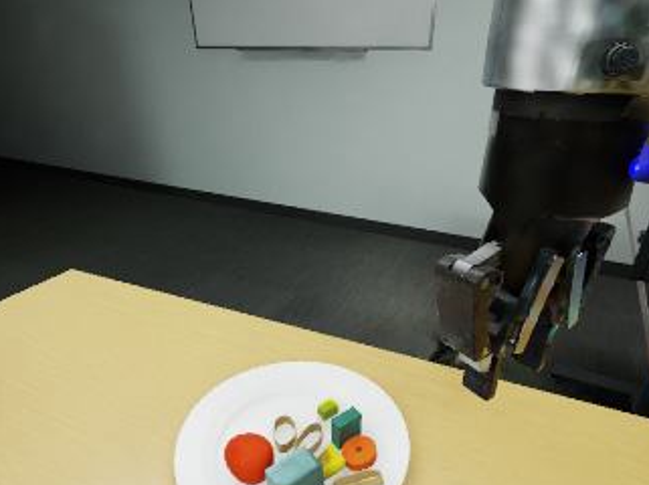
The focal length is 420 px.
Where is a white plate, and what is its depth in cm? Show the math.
Pixel: (209, 421)
Edges: (174, 459), (408, 459)
Span in pixels = 408 - 174 = 234 px
Actual span ≈ 21.7 cm
Distance = focal length · actual span / span in pixels = 420 · 21.7 / 234 = 38.9 cm
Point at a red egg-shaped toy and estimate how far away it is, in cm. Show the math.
Pixel: (251, 455)
Edges: (249, 432), (249, 484)
Span in pixels = 484 - 432 = 52 px
Actual span ≈ 4.3 cm
Distance = focal length · actual span / span in pixels = 420 · 4.3 / 52 = 34.7 cm
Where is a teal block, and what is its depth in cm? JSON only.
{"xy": [292, 475], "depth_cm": 35.6}
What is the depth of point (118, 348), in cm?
56.5
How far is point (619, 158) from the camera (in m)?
0.19
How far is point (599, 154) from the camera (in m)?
0.18
